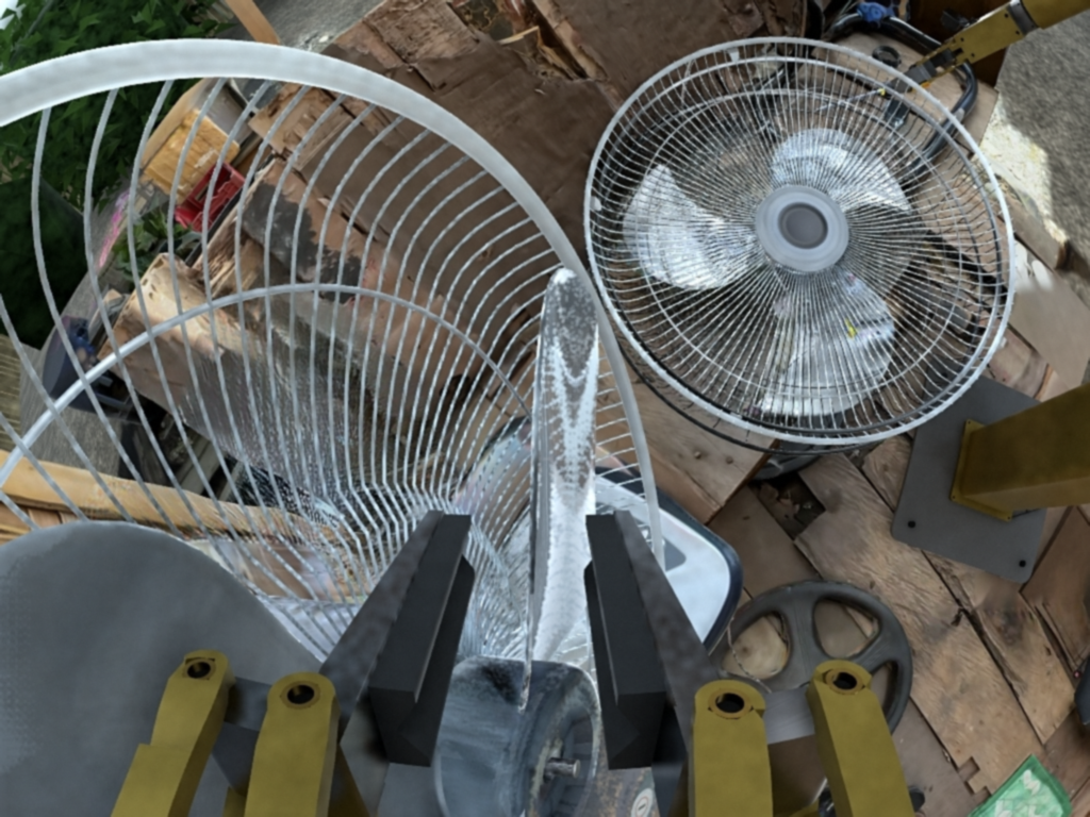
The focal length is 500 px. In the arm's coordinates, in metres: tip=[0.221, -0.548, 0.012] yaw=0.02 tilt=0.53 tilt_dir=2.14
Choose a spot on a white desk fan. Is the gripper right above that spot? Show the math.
White desk fan: pixel (681, 559)
Spot straight below the gripper: (533, 547)
Gap right in the picture ≈ 0.029 m
Gap up in the picture ≈ -0.037 m
Picture right, in the arm's axes = (cos(yaw), sin(yaw)) = (cos(0.02), sin(0.02)) = (1.000, 0.020)
Picture up, in the arm's axes = (-sin(yaw), cos(yaw)) = (-0.020, 1.000)
Move = gap right × picture right + gap up × picture up = 0.029 × (1.000, 0.020) + (-0.037) × (-0.020, 1.000) = (0.030, -0.036) m
New position = tip + move = (0.221, -0.548) + (0.030, -0.036) = (0.251, -0.584) m
Distance to move = √(0.030² + (-0.036)²) = 0.047 m
Lined up (within 0.02 m)? 0.047 ≥ 0.02, so no
